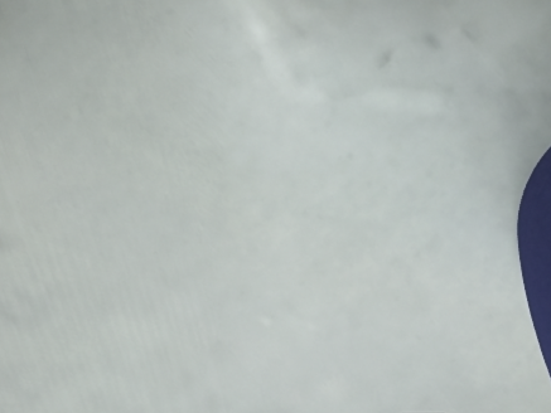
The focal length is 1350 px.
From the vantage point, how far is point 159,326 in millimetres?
286

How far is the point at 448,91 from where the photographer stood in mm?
279

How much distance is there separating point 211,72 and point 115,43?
20 mm

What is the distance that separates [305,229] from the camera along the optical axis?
0.929ft

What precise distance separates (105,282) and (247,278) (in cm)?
2.9

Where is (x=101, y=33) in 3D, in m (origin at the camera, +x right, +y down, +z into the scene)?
(-0.034, -0.034, 0.269)

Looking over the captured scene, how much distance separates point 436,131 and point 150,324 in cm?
7.2

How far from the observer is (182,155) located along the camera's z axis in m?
0.277

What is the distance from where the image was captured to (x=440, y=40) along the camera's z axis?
0.276 metres

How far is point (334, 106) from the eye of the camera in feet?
0.910

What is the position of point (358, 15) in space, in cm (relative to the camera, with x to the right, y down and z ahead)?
(1.7, -3.9, 27.3)

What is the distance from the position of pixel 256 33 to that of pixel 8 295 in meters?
0.074

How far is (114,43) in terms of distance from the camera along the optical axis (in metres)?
0.270

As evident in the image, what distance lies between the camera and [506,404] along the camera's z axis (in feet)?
0.978

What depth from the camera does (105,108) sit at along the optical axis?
0.896ft

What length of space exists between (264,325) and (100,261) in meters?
0.037

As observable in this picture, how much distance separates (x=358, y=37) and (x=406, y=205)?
37 mm

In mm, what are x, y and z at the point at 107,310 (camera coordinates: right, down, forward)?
(-35, 22, 284)
